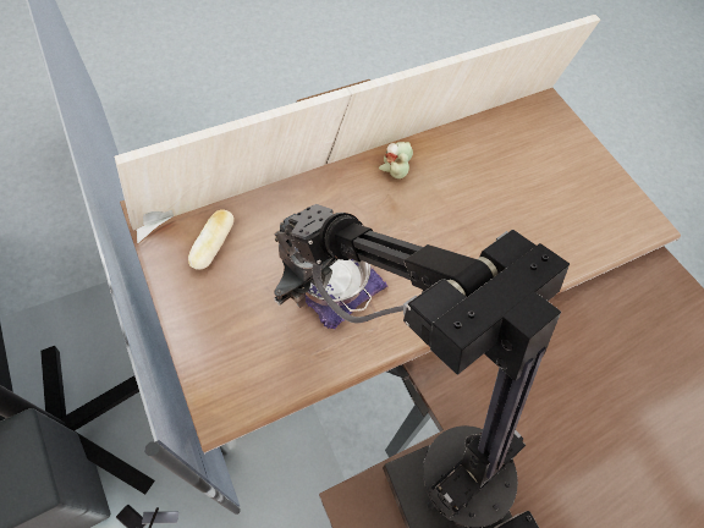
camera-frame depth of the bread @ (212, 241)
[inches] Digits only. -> 29.8
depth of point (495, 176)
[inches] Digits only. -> 34.8
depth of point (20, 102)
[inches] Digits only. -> 72.7
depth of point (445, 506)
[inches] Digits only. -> 20.4
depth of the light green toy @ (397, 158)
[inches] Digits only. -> 33.6
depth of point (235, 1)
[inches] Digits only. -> 86.5
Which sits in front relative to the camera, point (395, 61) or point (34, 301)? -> point (34, 301)
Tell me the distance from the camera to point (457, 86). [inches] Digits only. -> 34.0
